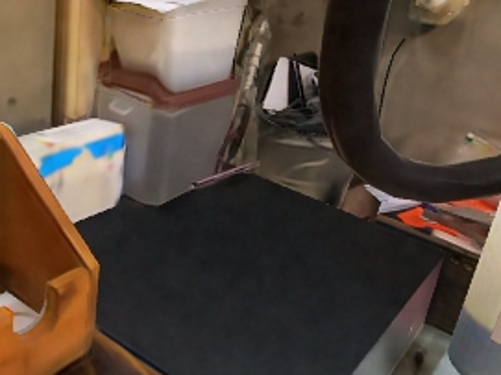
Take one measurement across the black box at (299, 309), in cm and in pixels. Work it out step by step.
Real size ~ 32.5 cm
Edge pixels: (149, 206), (391, 372)
Size in pixels = sqrt((391 - 149)**2 + (372 - 206)**2) = 293 px
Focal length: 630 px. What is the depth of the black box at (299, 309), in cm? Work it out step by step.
Depth = focal length * real size / size in pixels = 630 * 32.5 / 293 = 69.9 cm
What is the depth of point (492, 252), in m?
0.48
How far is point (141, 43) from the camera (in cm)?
68.8
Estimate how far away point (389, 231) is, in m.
0.78
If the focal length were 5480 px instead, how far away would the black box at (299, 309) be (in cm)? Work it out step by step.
Depth = focal length * real size / size in pixels = 5480 * 32.5 / 293 = 607.8 cm
